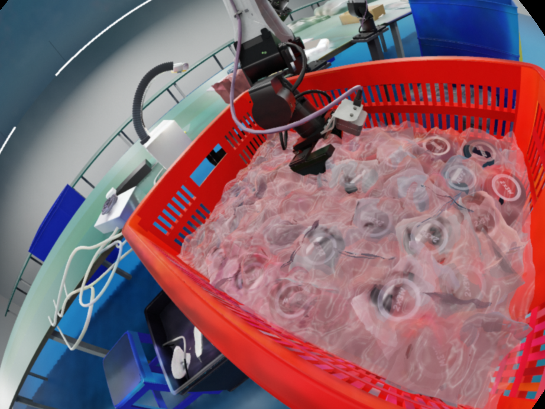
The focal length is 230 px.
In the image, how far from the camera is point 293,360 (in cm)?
12.5

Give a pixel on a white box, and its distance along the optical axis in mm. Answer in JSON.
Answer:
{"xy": [162, 146], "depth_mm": 658}

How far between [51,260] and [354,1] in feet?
7.34

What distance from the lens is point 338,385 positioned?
106mm

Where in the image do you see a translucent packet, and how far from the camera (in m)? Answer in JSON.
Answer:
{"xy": [319, 238], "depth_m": 0.328}

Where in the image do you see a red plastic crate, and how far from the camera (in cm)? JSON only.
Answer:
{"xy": [354, 363], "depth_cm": 20.2}

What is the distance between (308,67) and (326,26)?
97.9cm

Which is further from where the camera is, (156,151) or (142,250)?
(156,151)

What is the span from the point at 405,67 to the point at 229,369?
1.03 metres

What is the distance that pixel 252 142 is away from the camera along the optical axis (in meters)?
0.60

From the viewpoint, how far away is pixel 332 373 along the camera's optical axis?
162 millimetres

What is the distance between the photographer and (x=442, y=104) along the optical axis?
0.30m

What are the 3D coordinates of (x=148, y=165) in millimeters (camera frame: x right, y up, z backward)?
(-476, 156, -787)

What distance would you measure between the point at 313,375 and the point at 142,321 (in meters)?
1.74

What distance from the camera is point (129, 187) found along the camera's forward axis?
769mm

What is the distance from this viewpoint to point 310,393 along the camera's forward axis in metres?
0.09

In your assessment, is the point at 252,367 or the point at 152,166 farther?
the point at 152,166

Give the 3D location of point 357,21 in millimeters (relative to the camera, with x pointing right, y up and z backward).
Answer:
(510, 1082, -989)

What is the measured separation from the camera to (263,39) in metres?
0.30

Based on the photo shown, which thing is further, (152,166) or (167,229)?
(152,166)
